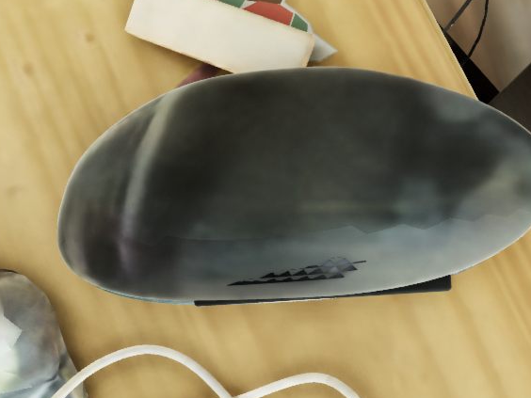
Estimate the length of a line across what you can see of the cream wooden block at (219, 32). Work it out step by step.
True size ≈ 2.5 cm
Edge pixels: (209, 63), (230, 4)
Size in the image = √((230 − 209)² + (63 − 4)²) = 63 px
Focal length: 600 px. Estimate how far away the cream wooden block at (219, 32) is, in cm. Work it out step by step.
Distance from the camera = focal length × true size / size in the image = 600 × 2.5 / 63 = 23.8 cm
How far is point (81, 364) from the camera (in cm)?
25.6
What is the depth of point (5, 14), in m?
0.272
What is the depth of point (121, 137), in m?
0.208
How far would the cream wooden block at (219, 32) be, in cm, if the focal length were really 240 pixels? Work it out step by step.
Distance from the camera = focal length × true size / size in the image = 240 × 2.5 / 63 = 9.5 cm
